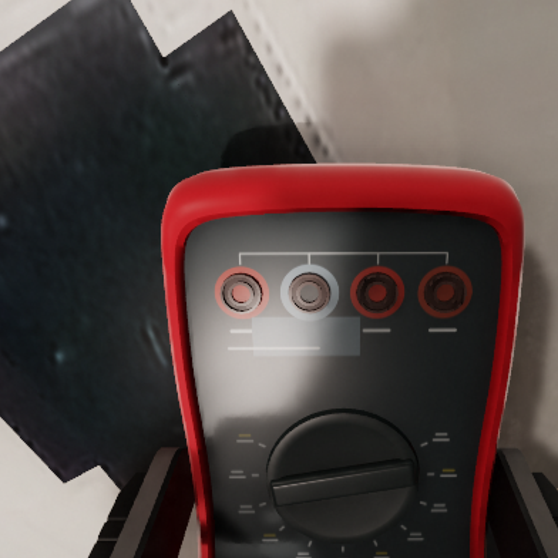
Question: Report the depth value at pixel 439,535.
A) 3.7 in
B) 2.5 in
Answer: A) 3.7 in

Question: Let me know the depth of pixel 308,494.
A) 15.8 in
B) 7.6 in
C) 3.6 in
Answer: C) 3.6 in

Question: In this image, which is closer: pixel 272,450 or pixel 37,120?
A) pixel 272,450
B) pixel 37,120
Answer: A) pixel 272,450

Question: Along the viewing direction, how far away is pixel 330,543?
A) 12.3 in
B) 3.8 in
C) 6.9 in
D) 22.2 in
Answer: B) 3.8 in

Question: Nearer to camera: pixel 420,202, or pixel 469,510?
A) pixel 420,202
B) pixel 469,510
Answer: A) pixel 420,202

Question: How far off is pixel 439,535 from pixel 308,494?
A) 1.6 in
B) 1.0 in
C) 0.6 in
D) 0.4 in
Answer: A) 1.6 in

Question: Between pixel 469,510 and pixel 37,120, how far is it?
A) 6.7 in
B) 4.7 in
Answer: A) 6.7 in

